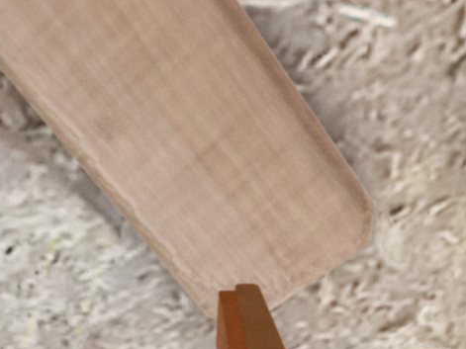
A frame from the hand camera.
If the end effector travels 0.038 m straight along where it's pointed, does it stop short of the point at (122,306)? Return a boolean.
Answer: True
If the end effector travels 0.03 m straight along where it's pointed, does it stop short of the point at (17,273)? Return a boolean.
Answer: True
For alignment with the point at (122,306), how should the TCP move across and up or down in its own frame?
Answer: 0.007 m right / 0.031 m down
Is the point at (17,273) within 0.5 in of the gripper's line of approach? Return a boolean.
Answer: False
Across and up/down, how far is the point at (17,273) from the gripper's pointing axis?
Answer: 0.019 m left / 0.020 m down
